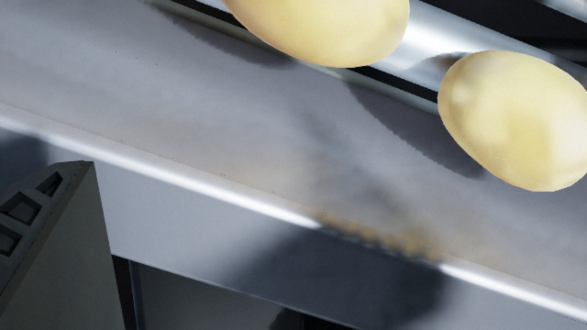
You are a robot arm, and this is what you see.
Depth to the potato at (489, 92), please.
0.132m

Quick check: how far is the point at (213, 144) from the potato at (489, 92)?
0.061m

Can you tell how far the point at (153, 79) is from the camera?
0.140m

What is the distance between the point at (72, 258) and the point at (567, 258), measured point to point?
0.121m

